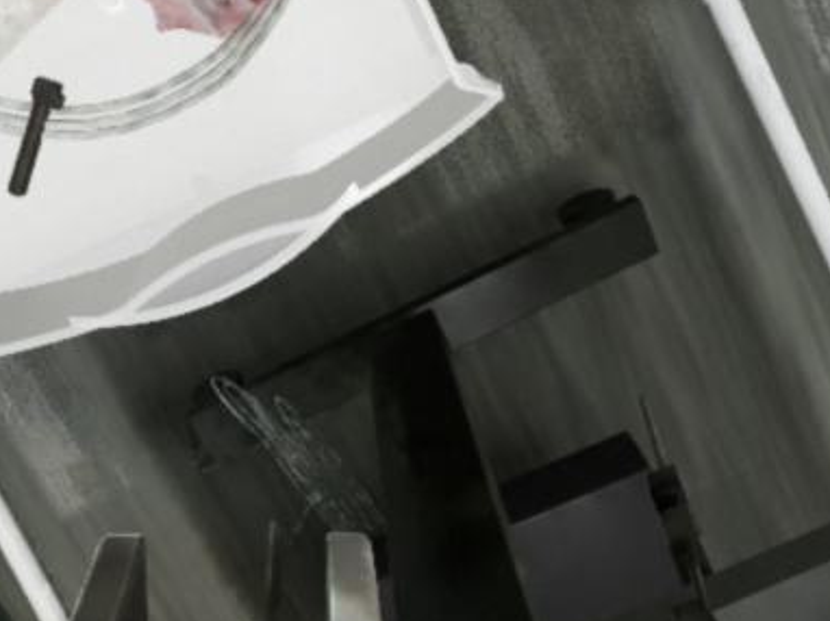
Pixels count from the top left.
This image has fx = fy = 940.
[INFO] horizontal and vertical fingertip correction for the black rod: Left 6.0 centimeters; up 6.6 centimeters
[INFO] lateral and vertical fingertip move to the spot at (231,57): Left 0.9 centimeters; up 7.8 centimeters
